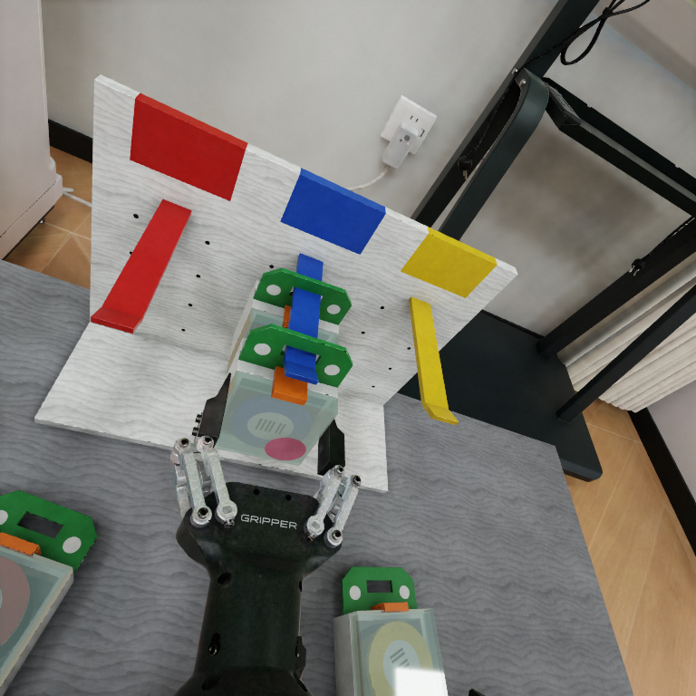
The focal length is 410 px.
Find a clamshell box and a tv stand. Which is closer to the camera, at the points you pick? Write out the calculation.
Clamshell box: pixel (401, 660), depth ~ 32.9 cm
Tv stand: pixel (517, 381), depth ~ 103.4 cm
Comparison: 32.9 < 103.4
Closer: clamshell box
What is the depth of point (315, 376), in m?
0.272
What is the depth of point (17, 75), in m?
0.538
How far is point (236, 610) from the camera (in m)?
0.195
